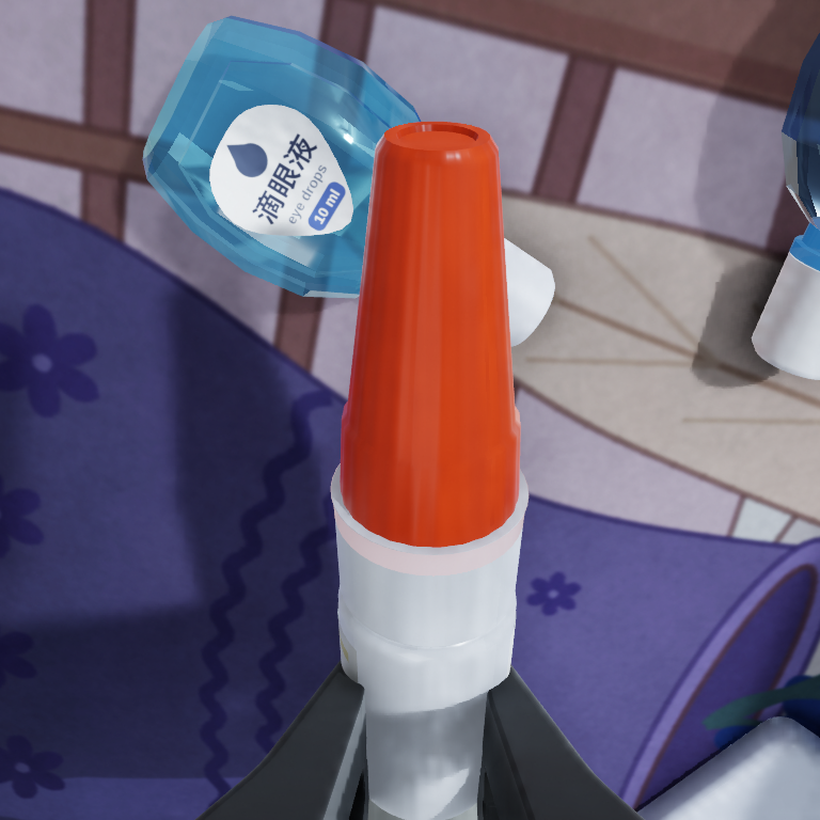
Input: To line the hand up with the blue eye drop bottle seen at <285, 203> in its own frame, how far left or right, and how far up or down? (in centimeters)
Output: Move 1.7 cm to the left and 6.2 cm up.
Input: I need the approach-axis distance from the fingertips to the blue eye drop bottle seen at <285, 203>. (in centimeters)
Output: About 1.3 cm.
